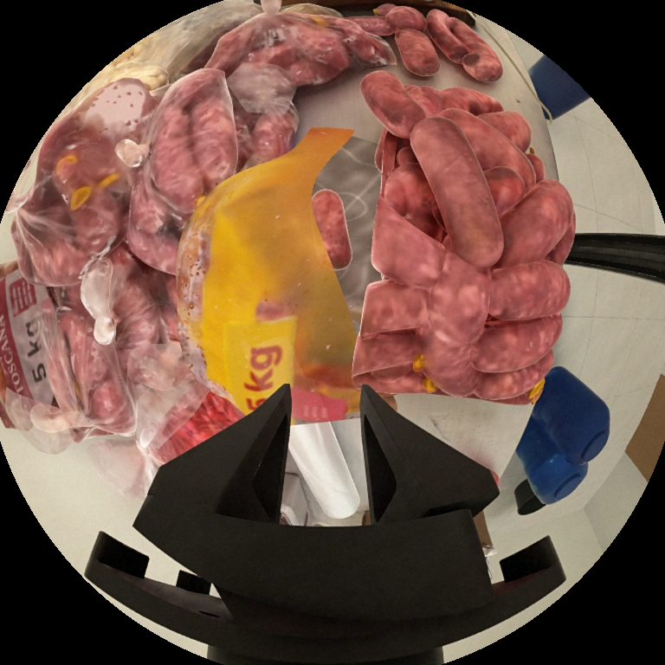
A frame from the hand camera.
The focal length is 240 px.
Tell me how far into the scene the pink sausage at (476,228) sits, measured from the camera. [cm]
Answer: 11.6 centimetres
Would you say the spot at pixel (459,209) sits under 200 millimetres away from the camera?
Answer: yes
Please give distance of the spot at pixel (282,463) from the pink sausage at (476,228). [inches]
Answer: 6.3 inches
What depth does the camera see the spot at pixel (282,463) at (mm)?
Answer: 90 millimetres
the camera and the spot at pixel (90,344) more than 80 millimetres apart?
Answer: yes
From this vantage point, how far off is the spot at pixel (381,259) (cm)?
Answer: 15.0 centimetres
